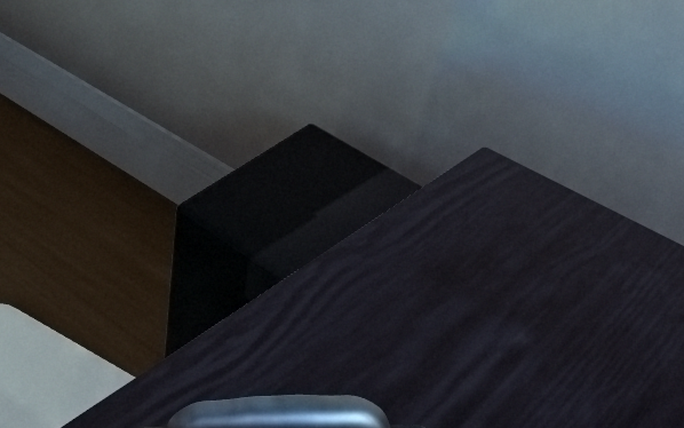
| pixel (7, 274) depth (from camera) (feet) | 4.9 |
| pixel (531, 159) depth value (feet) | 4.3 |
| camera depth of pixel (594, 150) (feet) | 4.1 |
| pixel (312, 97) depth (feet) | 4.9 |
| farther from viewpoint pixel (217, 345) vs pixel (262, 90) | pixel (262, 90) |
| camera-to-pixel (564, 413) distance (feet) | 1.2 |
